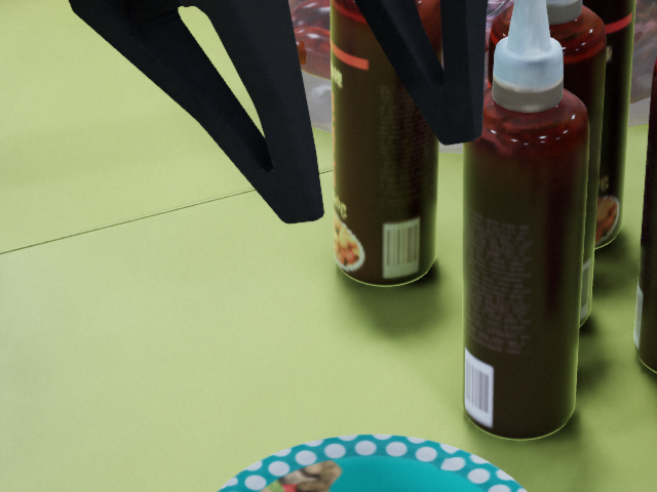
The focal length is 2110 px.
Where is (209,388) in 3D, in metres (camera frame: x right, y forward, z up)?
(-0.053, 0.939, -0.064)

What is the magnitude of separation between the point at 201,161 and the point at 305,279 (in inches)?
4.92

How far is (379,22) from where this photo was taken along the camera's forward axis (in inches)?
21.52

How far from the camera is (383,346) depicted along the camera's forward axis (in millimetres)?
962

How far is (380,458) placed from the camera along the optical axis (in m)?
0.58

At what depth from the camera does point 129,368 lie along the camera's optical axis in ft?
3.13

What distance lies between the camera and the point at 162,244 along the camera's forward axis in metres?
1.04

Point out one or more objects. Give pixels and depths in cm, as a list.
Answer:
- sauce bottle (535, 366): 87.8 cm

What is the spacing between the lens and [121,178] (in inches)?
42.96

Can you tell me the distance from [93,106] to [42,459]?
0.31m

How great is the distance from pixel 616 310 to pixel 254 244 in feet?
0.60

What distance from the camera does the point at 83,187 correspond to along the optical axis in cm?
108.5

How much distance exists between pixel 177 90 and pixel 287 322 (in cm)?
47.5

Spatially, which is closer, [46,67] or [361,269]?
[361,269]

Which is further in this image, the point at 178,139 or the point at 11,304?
the point at 178,139

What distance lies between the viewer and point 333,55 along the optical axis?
0.95 m

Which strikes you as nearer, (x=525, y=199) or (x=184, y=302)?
(x=525, y=199)

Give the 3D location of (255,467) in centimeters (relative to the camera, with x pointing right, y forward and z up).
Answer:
(-2.0, 57.5, -6.1)
